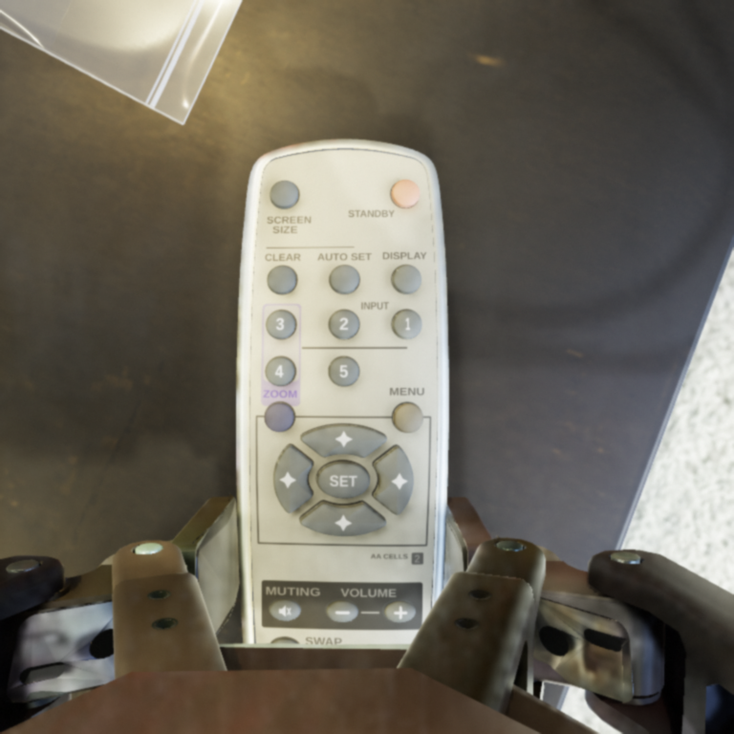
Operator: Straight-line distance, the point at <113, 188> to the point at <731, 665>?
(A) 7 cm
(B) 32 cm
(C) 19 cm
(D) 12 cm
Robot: C
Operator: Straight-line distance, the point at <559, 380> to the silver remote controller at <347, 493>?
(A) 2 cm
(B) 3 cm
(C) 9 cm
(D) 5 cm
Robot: C
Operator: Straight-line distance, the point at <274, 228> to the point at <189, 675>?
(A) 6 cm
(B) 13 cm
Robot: B
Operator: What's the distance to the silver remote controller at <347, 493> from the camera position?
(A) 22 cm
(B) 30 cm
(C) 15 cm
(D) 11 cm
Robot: C
